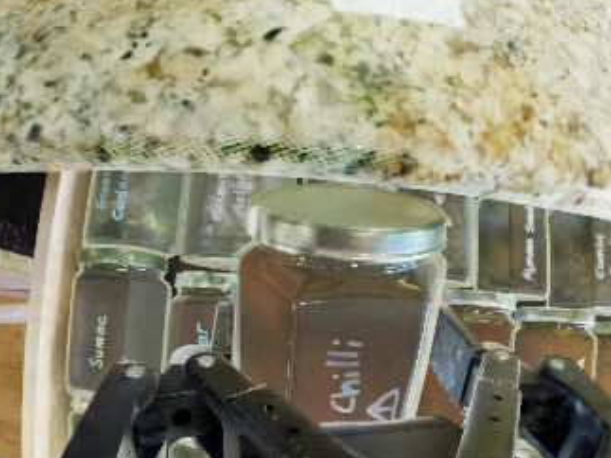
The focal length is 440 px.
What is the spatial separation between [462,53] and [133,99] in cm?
16.7

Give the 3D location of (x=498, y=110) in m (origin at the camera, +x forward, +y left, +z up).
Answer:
(0.204, -0.097, 0.061)

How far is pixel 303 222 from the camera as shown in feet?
0.387

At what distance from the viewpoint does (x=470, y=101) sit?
20.4 cm

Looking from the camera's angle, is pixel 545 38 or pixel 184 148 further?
pixel 545 38

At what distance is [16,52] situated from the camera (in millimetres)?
204

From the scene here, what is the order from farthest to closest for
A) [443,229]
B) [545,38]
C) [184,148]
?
[545,38], [184,148], [443,229]

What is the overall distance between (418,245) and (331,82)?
111mm

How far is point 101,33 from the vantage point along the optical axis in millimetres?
207

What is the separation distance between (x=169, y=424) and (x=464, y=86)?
0.647 feet

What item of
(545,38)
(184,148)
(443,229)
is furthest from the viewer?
(545,38)

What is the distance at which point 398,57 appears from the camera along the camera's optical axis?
0.208 m

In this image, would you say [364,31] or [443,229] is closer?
[443,229]

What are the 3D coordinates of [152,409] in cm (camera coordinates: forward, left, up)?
(10.2, 3.9, -4.6)

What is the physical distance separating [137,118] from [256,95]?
0.057 meters

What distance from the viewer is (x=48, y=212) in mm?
257

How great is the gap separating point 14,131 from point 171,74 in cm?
8.8

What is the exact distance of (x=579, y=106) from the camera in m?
0.209

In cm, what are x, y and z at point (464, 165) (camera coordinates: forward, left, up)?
(19.9, -7.5, 3.1)

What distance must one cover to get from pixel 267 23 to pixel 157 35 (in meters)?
0.056

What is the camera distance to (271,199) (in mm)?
146

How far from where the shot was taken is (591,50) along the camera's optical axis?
22.0 cm

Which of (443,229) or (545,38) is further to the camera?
(545,38)
